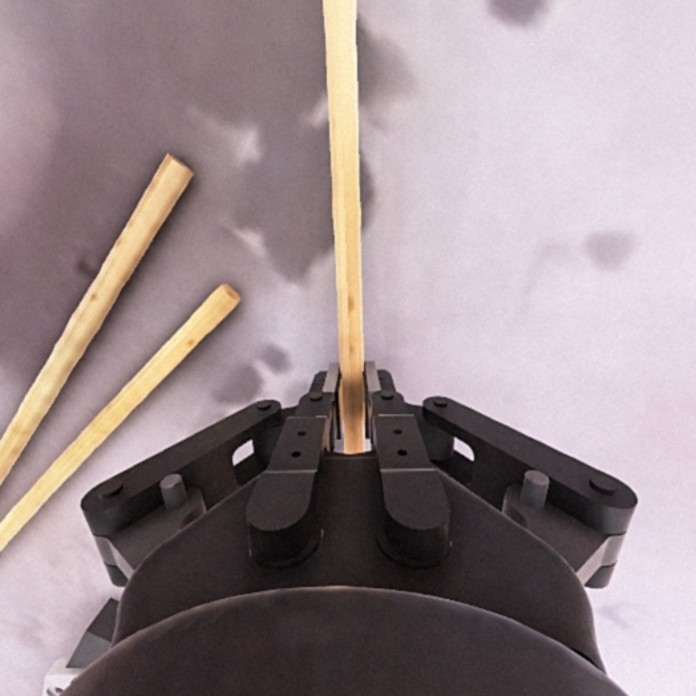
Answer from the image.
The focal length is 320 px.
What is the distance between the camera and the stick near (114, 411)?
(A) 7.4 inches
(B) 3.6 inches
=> A
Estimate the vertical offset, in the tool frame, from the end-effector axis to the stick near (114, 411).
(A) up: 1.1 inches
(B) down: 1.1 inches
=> B
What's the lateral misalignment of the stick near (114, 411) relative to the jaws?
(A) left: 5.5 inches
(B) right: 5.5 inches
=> A
